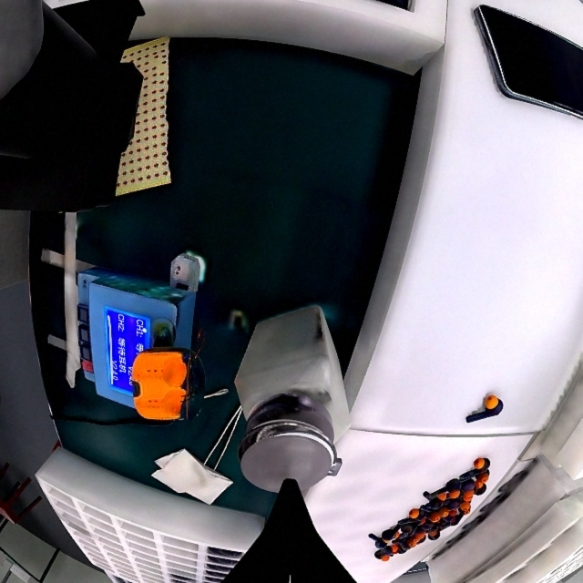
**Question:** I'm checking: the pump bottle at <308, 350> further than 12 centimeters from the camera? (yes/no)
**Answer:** Yes.

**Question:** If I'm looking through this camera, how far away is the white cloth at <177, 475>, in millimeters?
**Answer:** About 284 millimeters.

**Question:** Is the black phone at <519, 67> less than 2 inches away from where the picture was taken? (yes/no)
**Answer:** No.

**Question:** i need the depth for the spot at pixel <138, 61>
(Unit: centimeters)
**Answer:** About 16.9 centimeters.

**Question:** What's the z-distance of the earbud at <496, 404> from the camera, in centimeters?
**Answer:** About 18.3 centimeters.

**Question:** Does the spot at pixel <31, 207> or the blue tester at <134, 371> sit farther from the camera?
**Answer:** The blue tester at <134, 371>.

